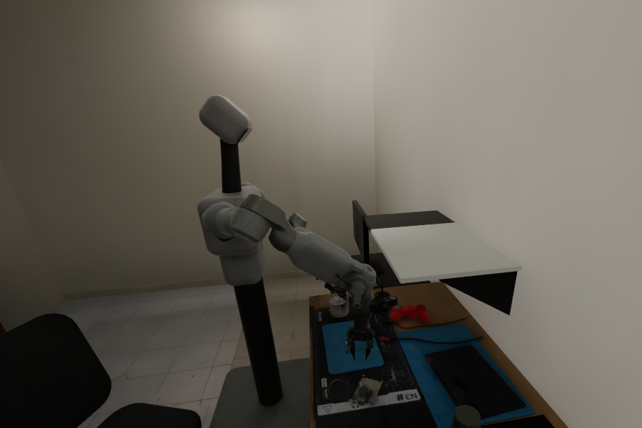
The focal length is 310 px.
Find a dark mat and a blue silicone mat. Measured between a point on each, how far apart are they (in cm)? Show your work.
Dark mat: pixel (474, 390), depth: about 99.5 cm
Blue silicone mat: pixel (417, 361), depth: about 112.9 cm
Offset in the image plane: about 16.6 cm
Depth offset = 112.9 - 99.5 = 13.4 cm
Total distance = sqrt(offset in the image plane^2 + depth offset^2) = sqrt(16.6^2 + 13.4^2) = 21.3 cm
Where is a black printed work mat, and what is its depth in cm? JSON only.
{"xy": [397, 385], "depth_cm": 102.7}
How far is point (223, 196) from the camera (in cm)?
118.0
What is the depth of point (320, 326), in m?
1.342
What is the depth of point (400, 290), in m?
1.615
